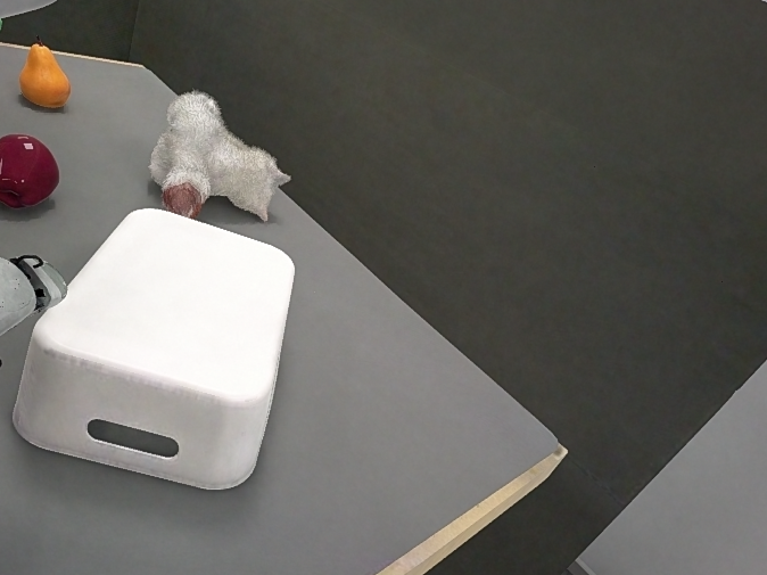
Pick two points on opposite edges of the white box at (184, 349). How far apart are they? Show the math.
Real size ≈ 18.3 cm
Edges: (43, 314), (277, 373)
Size in the image = √((277 − 43)² + (373 − 314)²) = 241 px
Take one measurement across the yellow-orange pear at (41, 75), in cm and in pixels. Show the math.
Real size ≈ 7.1 cm
Edges: (20, 88), (59, 65)
Size in the image = √((59 − 20)² + (88 − 65)²) = 45 px
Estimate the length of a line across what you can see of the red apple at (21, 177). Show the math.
Real size ≈ 8.6 cm
Edges: (21, 134), (21, 208)
Size in the image = 208 − 134 = 74 px
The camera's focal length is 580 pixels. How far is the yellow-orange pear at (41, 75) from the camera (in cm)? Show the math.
Distance from the camera = focal length × real size / size in the image = 580 × 7.1 / 45 = 91.5 cm
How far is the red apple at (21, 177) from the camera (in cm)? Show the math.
Distance from the camera = focal length × real size / size in the image = 580 × 8.6 / 74 = 67.4 cm
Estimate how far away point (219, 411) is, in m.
0.44
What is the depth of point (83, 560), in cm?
40.0
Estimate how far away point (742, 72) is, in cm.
69.0
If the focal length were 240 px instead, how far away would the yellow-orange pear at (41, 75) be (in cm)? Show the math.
Distance from the camera = focal length × real size / size in the image = 240 × 7.1 / 45 = 37.9 cm
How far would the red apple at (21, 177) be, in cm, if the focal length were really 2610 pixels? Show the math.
Distance from the camera = focal length × real size / size in the image = 2610 × 8.6 / 74 = 303.3 cm
